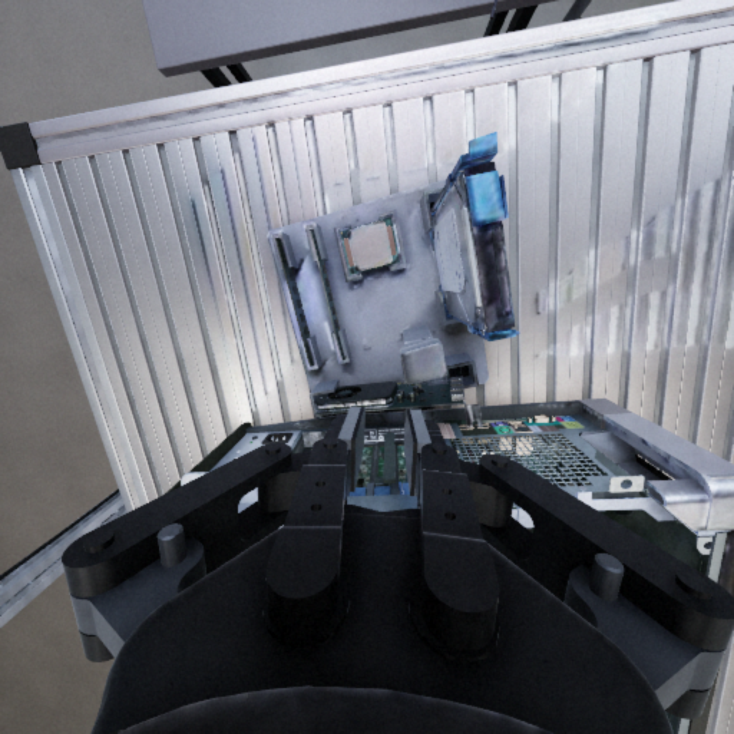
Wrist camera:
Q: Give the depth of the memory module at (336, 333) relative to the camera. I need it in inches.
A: About 14 inches.
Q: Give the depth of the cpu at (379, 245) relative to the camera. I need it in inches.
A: About 13 inches.
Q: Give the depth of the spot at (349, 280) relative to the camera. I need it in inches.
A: About 14 inches.
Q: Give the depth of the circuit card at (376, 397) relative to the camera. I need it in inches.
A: About 12 inches.
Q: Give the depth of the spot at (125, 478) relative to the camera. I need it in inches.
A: About 18 inches.
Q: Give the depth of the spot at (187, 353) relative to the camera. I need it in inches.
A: About 16 inches.
